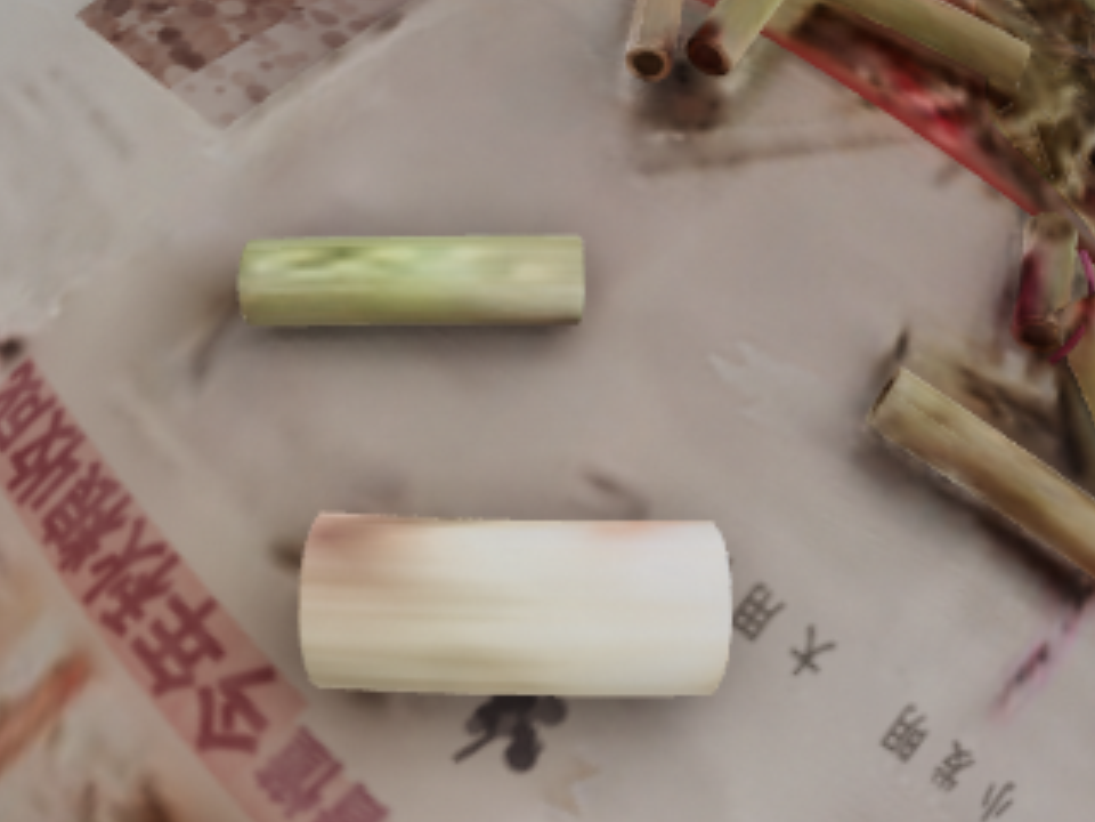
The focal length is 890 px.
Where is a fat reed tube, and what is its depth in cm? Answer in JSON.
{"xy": [662, 594], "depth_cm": 13.2}
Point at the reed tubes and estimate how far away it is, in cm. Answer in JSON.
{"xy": [1083, 532], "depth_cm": 15.8}
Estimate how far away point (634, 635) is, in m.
0.13
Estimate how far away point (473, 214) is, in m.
0.19
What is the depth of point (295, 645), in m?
0.15
